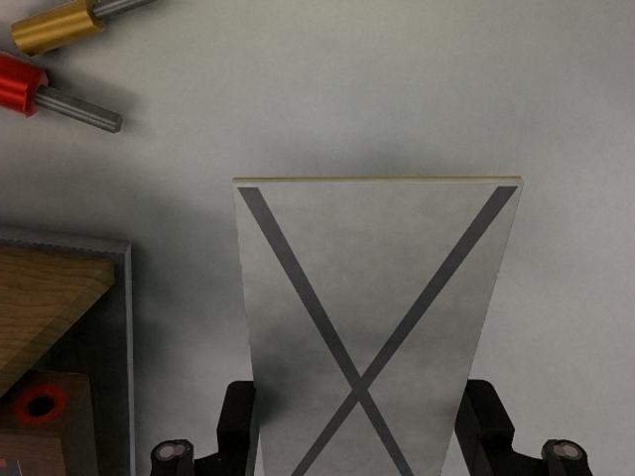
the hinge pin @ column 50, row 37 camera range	15.0 centimeters
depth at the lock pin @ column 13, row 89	15.3 centimeters
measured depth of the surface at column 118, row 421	26.1 centimeters
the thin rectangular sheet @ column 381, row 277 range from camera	10.9 centimeters
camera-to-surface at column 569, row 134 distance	18.9 centimeters
